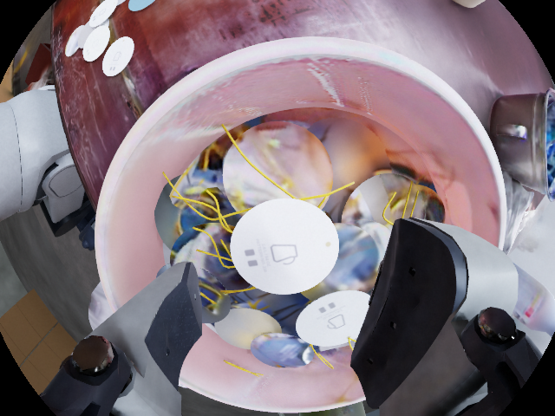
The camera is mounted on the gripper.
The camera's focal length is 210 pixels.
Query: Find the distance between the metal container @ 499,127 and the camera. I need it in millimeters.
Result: 136 millimeters
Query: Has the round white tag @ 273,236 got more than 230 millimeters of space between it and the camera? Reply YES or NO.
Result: NO
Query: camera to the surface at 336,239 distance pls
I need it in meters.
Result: 0.095 meters
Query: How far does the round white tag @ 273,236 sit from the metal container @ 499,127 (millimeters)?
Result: 297 millimeters
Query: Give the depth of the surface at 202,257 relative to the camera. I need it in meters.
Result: 0.108 meters
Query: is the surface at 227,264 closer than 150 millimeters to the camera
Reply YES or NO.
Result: YES
